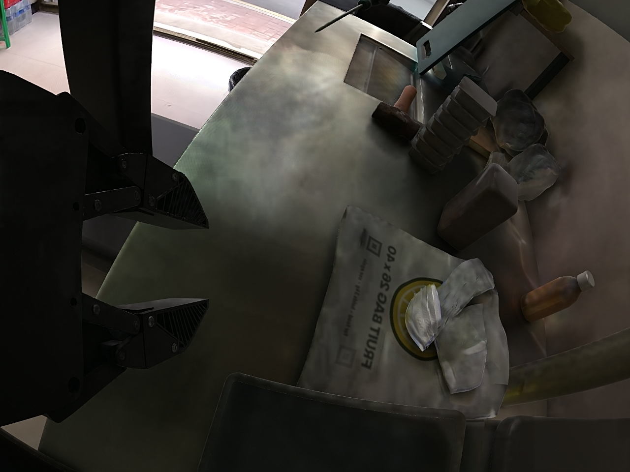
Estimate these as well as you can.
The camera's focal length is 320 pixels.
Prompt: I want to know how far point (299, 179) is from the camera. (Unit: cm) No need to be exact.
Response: approximately 38 centimeters

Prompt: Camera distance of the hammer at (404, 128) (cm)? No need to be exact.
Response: approximately 49 centimeters

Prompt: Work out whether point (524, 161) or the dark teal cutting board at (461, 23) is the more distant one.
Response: the dark teal cutting board at (461, 23)

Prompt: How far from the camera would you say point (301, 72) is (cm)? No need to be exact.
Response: approximately 51 centimeters

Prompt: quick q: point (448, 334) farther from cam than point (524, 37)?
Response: no

